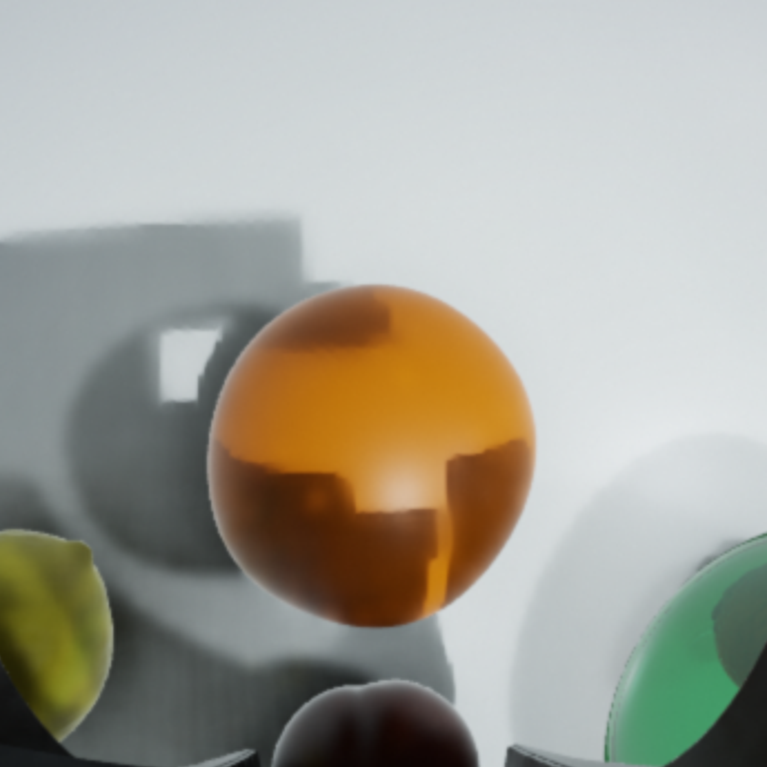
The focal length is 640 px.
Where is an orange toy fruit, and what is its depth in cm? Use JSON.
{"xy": [423, 412], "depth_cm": 10.8}
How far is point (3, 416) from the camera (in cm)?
15.2
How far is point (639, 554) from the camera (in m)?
0.193
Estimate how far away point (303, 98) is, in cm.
17.5
